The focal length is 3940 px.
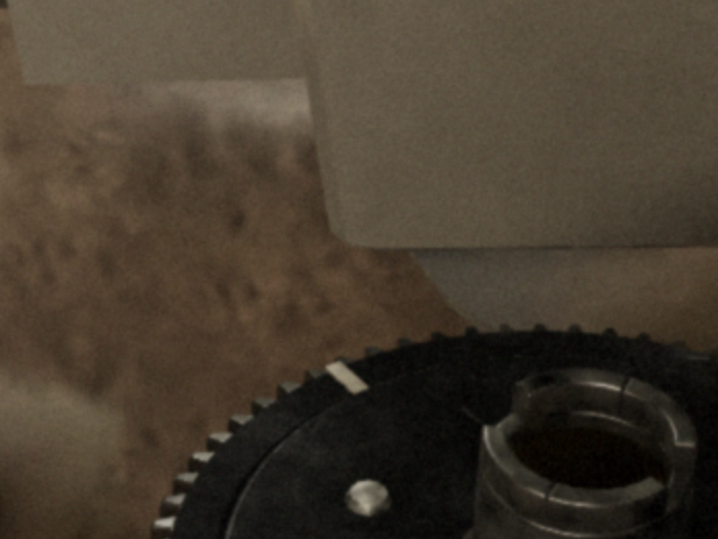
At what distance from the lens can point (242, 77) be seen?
0.666 m

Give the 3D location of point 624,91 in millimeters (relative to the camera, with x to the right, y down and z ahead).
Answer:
(43, -29, 639)

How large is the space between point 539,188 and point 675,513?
14.6 centimetres

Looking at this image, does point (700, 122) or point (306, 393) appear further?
point (700, 122)

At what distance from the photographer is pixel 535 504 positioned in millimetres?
510

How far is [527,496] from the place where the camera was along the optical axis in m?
0.510

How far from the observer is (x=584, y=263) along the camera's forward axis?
2.160 ft

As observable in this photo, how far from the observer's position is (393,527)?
53.9cm

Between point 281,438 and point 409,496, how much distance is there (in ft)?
0.075

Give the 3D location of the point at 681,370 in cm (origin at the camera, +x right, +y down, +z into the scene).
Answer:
(4.7, 1.5, 57.2)

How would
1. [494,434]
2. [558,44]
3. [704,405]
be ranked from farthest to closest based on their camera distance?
[558,44] → [704,405] → [494,434]

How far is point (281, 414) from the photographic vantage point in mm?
560

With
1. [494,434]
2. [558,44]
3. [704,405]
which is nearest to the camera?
[494,434]

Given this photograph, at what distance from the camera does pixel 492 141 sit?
2.130 ft

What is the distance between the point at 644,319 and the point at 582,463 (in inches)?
4.40

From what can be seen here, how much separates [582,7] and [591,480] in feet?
0.388

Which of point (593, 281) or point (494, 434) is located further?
point (593, 281)

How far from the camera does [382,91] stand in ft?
2.122

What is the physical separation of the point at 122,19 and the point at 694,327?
11.0cm

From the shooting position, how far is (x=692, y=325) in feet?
2.102

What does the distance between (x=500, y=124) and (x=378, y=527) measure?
0.411 ft

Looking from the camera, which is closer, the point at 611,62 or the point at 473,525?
the point at 473,525

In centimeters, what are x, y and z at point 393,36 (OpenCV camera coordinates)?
(0.6, -3.8, 64.0)
